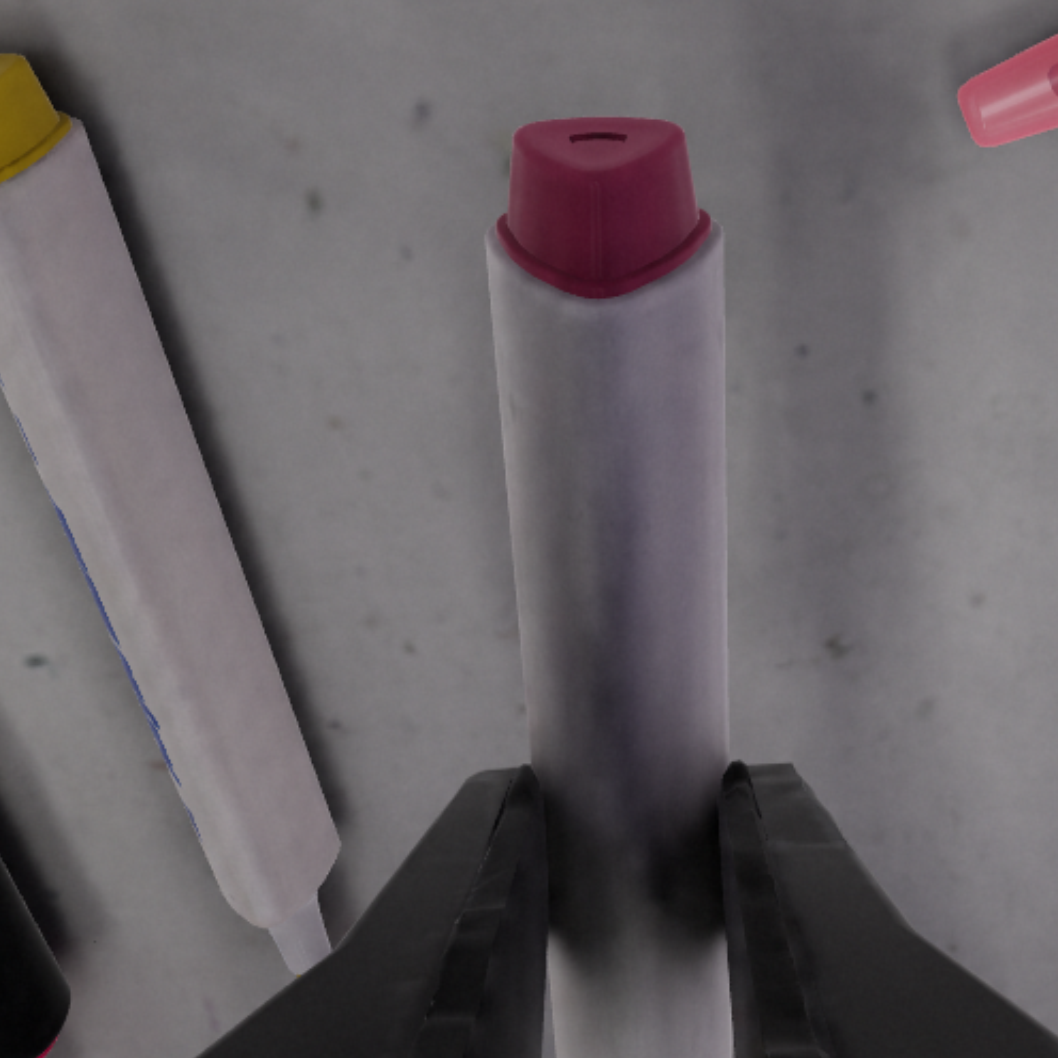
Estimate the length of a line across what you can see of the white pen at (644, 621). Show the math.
Physical span ≈ 1.4 cm
Endpoints: (518, 625), (726, 620)
Apparent span = sqrt((726 - 518)^2 + (625 - 620)^2) = 208 px
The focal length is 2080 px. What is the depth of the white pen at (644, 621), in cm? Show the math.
Depth = focal length * physical span / apparent span = 2080 * 1.4 / 208 = 14.0 cm
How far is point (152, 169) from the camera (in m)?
0.177
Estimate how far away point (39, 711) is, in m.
0.209
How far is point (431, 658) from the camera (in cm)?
21.1
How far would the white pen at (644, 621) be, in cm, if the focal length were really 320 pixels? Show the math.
Depth = focal length * physical span / apparent span = 320 * 1.4 / 208 = 2.2 cm
